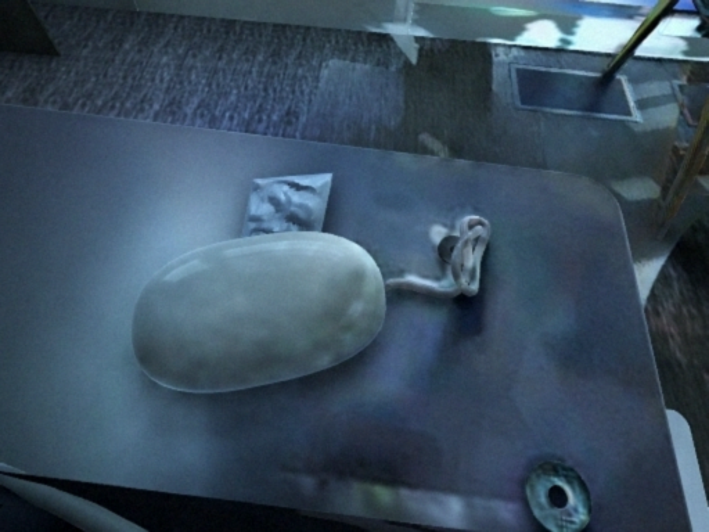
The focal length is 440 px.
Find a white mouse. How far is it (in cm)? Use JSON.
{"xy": [308, 311], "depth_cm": 13.7}
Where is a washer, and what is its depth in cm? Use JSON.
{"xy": [549, 518], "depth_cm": 13.6}
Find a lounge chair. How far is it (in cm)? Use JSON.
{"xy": [684, 24], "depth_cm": 129.6}
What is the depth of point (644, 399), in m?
0.158
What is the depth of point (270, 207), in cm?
17.6
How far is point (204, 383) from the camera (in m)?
0.136
